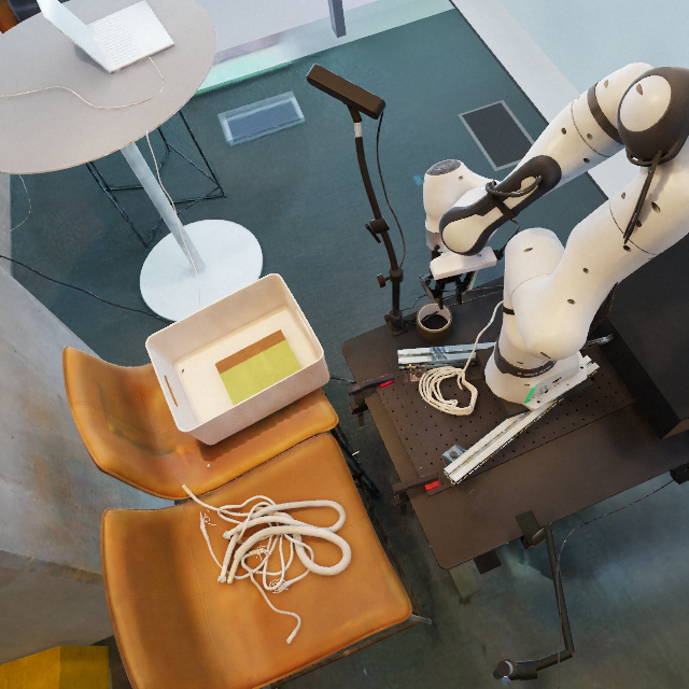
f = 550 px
Input: Tell me the distance from the camera to pixel column 481, row 488. Measure in feet. No need to be exact.
Output: Approx. 4ft.
Input: Which of the thick white rope @ column 241, row 550 and the laptop @ column 121, row 39 is the camera farther from?
Output: The laptop.
Input: i need the depth for the white basket @ column 262, row 317
Measure in feet. No need to be exact.
Output: Approx. 5ft.
Input: How far back from the lens is the leather chair @ column 151, row 453? Measure in feet. No need to be exact.
Output: Approx. 4ft.
Input: Based on this photo, what's the distance between the white cable coil @ column 473, row 389 and the thick white rope @ column 241, row 550? Measure in feet. No need to be exact.
Output: Approx. 2ft.
Input: Determine the distance from the laptop @ column 121, row 39 to the leather chair @ column 151, row 453. Measure in feet. No need to be exact.
Output: Approx. 4ft.
Input: Would the white cable coil @ column 473, row 389 be more than 2ft from the camera in this shot?
Output: Yes.
Input: Distance of pixel column 212, row 353 from the lens? Measure in feet. No need to be exact.
Output: Approx. 5ft.
